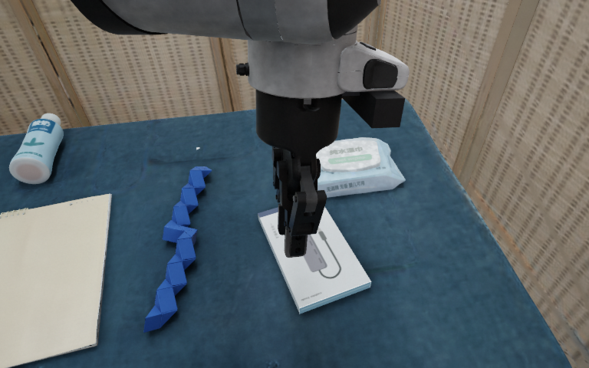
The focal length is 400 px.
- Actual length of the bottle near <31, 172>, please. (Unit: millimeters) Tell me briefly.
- Estimated 142 millimetres.
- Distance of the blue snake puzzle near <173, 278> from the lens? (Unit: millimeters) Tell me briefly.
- 575 millimetres from the camera.
